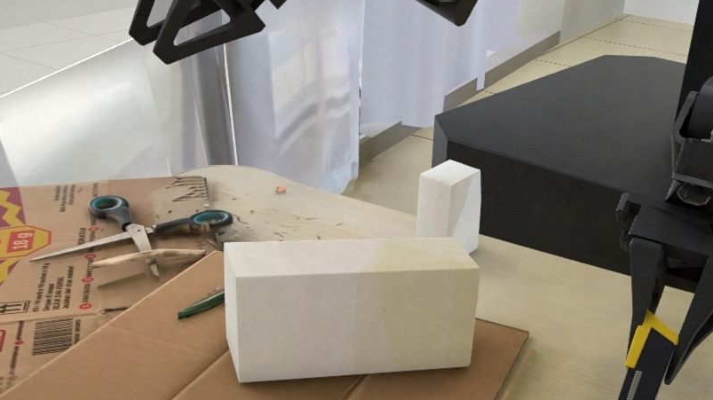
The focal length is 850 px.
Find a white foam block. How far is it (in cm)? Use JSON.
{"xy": [292, 333], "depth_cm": 51.9}
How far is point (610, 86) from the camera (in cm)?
121.6
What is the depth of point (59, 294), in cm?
60.6
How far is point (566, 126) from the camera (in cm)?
103.1
